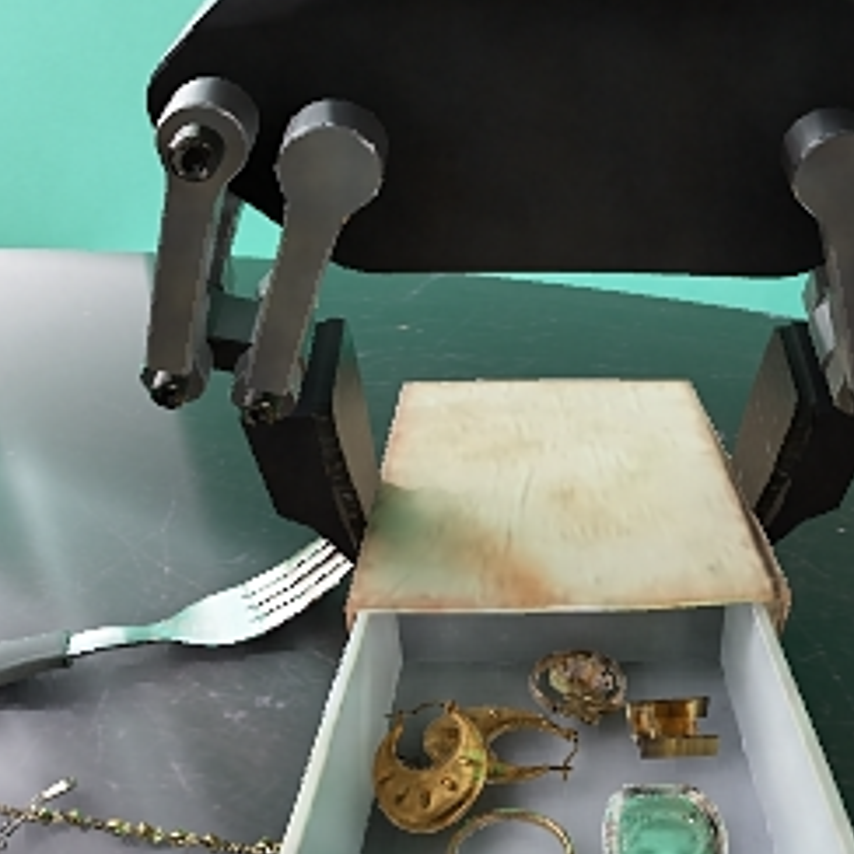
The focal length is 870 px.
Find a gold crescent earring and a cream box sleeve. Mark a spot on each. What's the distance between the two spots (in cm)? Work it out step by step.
Gold crescent earring: pixel (393, 789), depth ≈ 12.3 cm
Cream box sleeve: pixel (526, 540), depth ≈ 14.9 cm
Difference across the image ≈ 4.1 cm
Depth difference = 14.9 − 12.3 = 2.6 cm
Distance = √(difference across the image² + depth difference²) = √(4.1² + 2.6²) = 4.9 cm
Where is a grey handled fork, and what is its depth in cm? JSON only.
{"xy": [204, 624], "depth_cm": 20.2}
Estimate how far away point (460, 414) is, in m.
0.19
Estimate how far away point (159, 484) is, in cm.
26.7
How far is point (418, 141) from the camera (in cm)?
8.5
